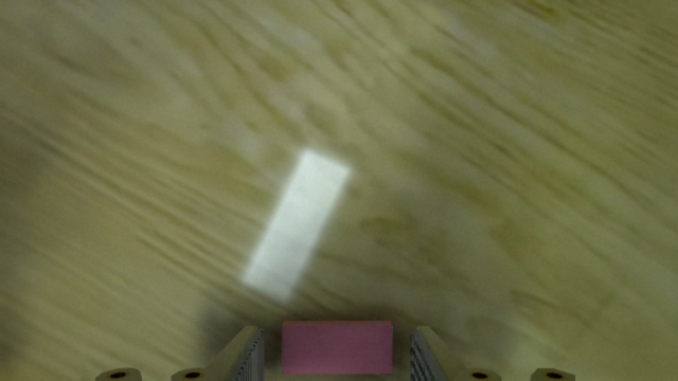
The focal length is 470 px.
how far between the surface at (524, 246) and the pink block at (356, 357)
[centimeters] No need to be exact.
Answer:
9 cm
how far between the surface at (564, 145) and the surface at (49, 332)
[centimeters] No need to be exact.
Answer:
23 cm
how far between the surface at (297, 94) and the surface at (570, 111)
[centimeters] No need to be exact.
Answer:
12 cm
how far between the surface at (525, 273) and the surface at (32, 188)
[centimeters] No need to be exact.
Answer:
21 cm
